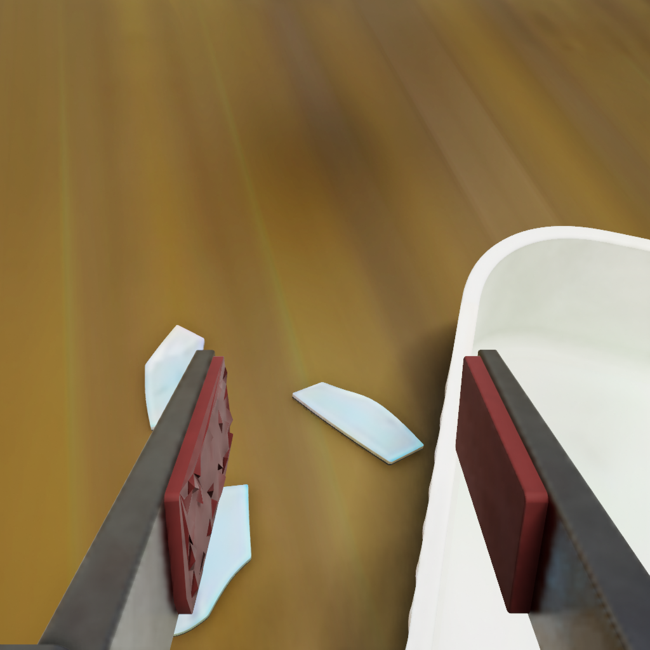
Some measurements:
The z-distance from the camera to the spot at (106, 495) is 24 cm.
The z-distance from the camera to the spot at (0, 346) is 28 cm.
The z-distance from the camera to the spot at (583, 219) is 37 cm.
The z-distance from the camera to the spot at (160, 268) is 32 cm.
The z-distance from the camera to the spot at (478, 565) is 24 cm.
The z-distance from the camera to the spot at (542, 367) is 29 cm.
